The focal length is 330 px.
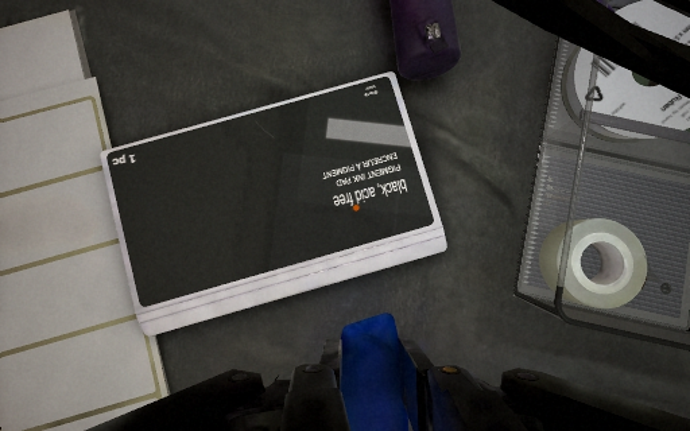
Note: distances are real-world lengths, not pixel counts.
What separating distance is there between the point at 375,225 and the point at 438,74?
112 millimetres

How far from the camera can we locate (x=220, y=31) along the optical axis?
237mm

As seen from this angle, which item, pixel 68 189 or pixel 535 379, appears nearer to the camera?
pixel 535 379

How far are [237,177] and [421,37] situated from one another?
0.139m

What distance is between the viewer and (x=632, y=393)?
0.212m

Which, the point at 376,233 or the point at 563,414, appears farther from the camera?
the point at 376,233

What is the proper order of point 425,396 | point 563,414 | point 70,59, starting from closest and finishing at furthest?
1. point 563,414
2. point 425,396
3. point 70,59

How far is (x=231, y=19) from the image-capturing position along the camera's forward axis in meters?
0.238

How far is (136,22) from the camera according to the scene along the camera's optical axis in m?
0.238

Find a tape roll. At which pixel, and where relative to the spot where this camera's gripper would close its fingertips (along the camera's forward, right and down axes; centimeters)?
[620, 267], offset (6.7, 15.7, -2.9)

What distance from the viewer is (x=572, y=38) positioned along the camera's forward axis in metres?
0.043

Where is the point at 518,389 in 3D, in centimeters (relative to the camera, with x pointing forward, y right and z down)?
(8.1, 4.2, 4.3)

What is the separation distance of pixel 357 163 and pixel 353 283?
7.8 cm

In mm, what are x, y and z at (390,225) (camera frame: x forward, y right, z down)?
(207, 28, 6)

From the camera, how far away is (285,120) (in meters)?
0.214

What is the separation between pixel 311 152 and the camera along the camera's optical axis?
21.2cm

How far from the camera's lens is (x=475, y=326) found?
8.61 inches

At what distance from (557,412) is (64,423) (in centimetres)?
27.4
